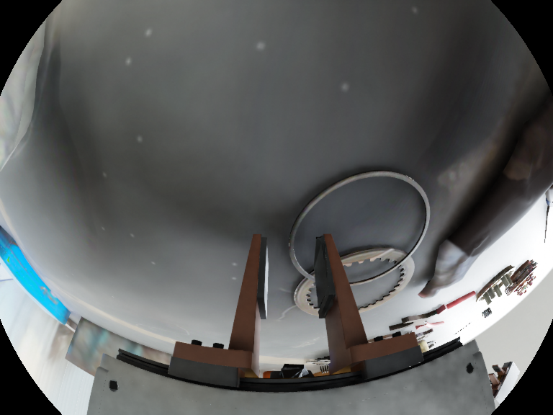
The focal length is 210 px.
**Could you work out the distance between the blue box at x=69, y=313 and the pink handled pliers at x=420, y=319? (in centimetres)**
90.1 centimeters

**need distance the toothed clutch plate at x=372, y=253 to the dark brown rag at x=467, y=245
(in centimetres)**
8.8 centimeters

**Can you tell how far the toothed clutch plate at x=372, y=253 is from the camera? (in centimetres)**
13.0 centimeters

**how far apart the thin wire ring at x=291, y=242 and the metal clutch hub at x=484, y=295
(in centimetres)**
44.2 centimeters

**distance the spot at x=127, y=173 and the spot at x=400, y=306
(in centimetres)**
29.4 centimeters

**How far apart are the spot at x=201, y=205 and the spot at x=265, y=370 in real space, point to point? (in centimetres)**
55.5 centimeters

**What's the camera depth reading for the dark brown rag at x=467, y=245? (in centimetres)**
11.2 centimeters

